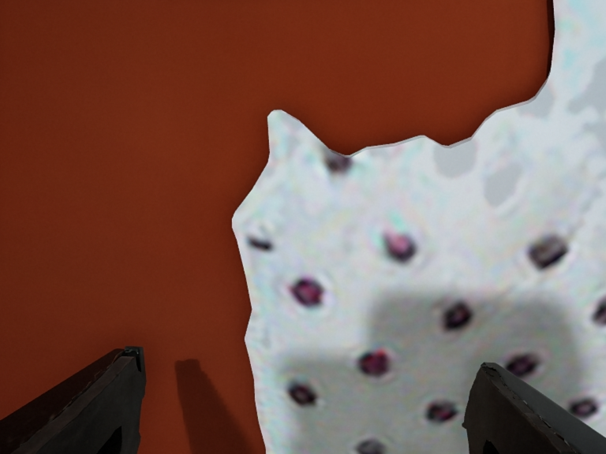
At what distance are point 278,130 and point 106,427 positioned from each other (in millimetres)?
56

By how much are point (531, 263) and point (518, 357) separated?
0.02 metres

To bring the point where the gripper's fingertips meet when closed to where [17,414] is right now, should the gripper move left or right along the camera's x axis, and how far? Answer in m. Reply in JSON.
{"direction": "left", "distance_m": 0.038}

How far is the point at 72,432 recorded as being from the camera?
0.217 ft

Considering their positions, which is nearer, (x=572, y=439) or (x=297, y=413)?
(x=572, y=439)

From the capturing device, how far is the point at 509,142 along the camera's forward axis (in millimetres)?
90

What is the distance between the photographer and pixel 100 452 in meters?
0.09

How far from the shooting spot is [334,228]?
0.320 ft

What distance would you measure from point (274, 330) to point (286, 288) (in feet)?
0.04

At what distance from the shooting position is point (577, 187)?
0.09 meters

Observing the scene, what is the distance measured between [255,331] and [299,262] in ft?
0.07

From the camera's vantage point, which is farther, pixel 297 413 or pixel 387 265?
pixel 297 413

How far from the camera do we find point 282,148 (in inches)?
3.65

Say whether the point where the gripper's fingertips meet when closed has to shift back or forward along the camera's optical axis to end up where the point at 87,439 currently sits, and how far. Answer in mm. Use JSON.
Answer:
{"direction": "back", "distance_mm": 25}

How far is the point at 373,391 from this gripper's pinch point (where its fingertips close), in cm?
2.4

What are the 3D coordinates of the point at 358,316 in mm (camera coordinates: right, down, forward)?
(11, 18, 105)

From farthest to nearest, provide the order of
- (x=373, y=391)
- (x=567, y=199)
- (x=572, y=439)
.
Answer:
(x=373, y=391), (x=567, y=199), (x=572, y=439)

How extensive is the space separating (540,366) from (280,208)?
66 mm

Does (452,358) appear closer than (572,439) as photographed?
No

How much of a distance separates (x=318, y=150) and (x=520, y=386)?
5.3 cm

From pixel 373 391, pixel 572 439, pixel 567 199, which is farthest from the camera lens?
pixel 373 391

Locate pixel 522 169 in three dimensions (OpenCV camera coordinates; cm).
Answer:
(4.0, -1.0, 9.2)

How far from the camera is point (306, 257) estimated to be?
0.331 feet

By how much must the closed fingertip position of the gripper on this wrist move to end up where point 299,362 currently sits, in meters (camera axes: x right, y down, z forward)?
(-0.001, 0.001, 0.017)

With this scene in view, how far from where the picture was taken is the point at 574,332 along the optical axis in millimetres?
105

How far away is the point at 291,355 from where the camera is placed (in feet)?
0.37

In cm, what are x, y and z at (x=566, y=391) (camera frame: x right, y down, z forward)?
(5.8, 3.6, 11.3)
